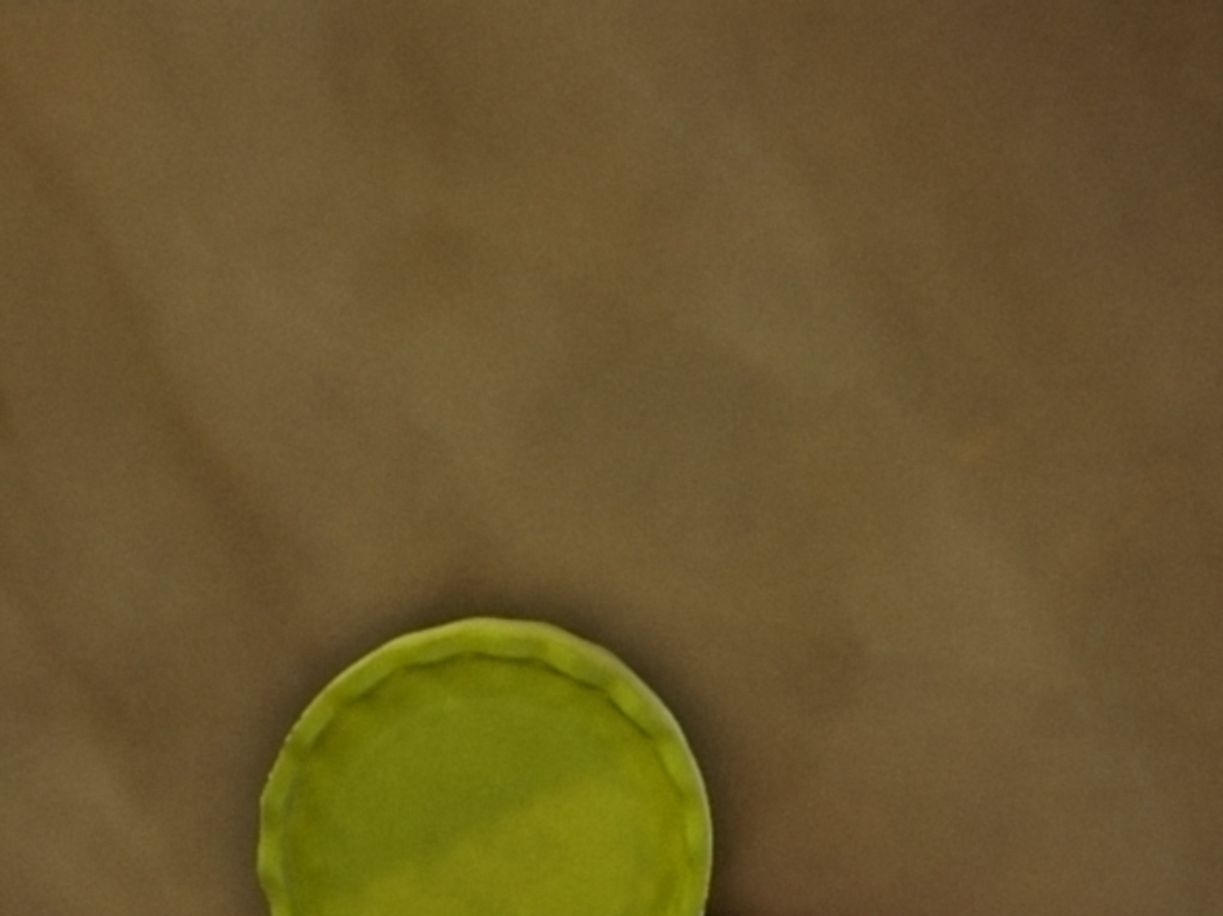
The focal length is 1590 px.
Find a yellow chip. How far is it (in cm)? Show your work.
Location: (518, 810)
Endpoints: (259, 844), (711, 844)
Size in pixels = 711 - 259 = 452 px
True size ≈ 3.2 cm
Depth = focal length × true size / size in pixels = 1590 × 3.2 / 452 = 11.3 cm
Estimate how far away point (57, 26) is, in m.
0.119
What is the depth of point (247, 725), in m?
0.128
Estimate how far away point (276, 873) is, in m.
0.112
